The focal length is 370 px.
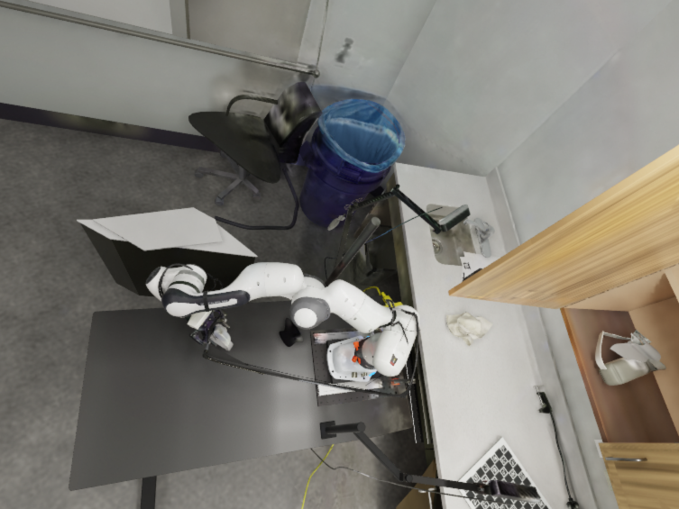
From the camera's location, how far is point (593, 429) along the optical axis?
5.075ft

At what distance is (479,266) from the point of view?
1996 mm

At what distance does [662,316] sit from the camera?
4.375 feet

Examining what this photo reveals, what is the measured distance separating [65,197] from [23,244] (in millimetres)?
372

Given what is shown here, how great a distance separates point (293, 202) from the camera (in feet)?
9.393

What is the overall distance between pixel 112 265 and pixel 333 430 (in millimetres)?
1445

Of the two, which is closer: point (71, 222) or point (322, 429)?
point (322, 429)

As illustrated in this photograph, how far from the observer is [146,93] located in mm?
2348

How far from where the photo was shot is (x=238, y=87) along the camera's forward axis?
2.346m

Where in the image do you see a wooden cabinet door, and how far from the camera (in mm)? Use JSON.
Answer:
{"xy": [586, 263], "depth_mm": 1015}

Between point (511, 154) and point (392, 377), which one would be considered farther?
point (511, 154)

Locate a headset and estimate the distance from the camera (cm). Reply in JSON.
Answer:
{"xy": [632, 352], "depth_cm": 123.7}

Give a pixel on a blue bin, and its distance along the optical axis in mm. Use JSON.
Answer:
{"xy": [340, 170], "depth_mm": 2204}

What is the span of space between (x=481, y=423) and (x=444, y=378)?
0.242 meters

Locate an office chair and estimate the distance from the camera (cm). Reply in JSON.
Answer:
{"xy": [262, 143], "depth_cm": 241.1}

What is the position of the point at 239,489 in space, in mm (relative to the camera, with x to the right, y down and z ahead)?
(-531, 1250, 1971)

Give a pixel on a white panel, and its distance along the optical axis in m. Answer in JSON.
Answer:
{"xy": [138, 228], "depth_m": 1.656}

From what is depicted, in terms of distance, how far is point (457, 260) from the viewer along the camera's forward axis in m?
2.162

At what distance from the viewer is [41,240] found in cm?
220.9

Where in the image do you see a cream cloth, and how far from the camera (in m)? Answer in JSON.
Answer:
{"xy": [466, 326], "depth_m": 1.741}

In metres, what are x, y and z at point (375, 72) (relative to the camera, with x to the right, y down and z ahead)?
(0.224, -1.128, 2.296)

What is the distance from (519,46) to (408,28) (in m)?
0.603

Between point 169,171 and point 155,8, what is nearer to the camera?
point 155,8
